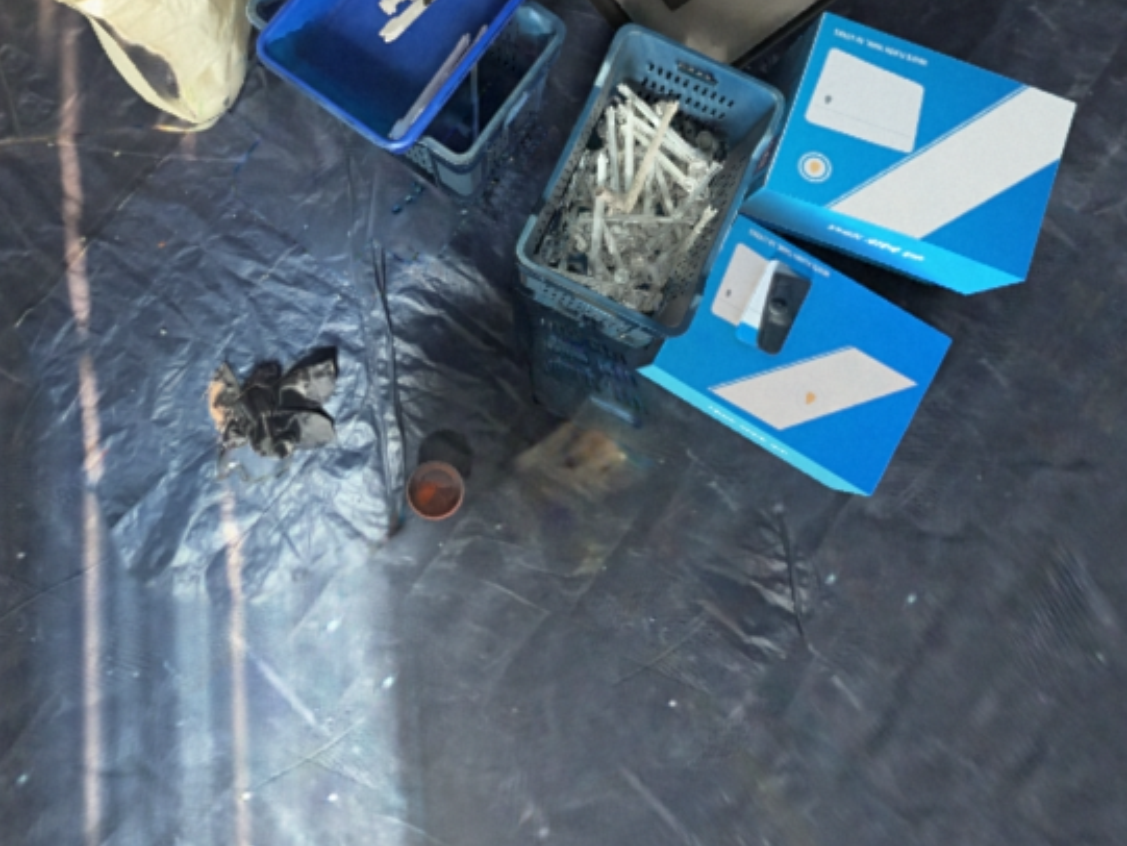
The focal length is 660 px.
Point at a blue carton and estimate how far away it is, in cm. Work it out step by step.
Pixel: (869, 396)
Opposite edges: (749, 437), (844, 277)
Size in the image = √((844 − 749)² + (437 − 277)²) = 186 px
Real size ≈ 36.3 cm
Distance from the camera = focal length × real size / size in the image = 660 × 36.3 / 186 = 128.8 cm
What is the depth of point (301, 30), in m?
1.198
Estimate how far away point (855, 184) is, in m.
1.171
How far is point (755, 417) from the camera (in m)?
1.259
